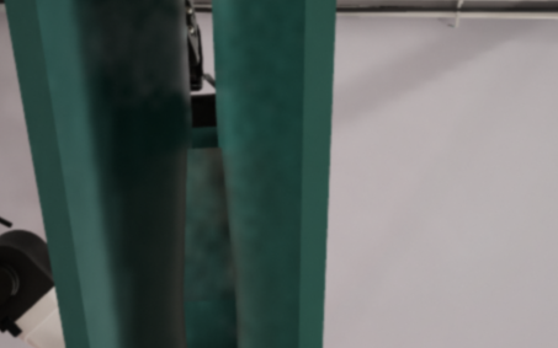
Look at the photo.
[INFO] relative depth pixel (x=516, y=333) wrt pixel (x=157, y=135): 0.83m
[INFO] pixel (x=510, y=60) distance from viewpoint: 0.81m
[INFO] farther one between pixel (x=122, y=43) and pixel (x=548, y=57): pixel (x=548, y=57)
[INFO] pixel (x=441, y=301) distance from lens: 0.90m
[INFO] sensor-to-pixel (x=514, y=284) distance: 0.91m
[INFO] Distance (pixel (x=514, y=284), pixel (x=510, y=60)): 0.30m
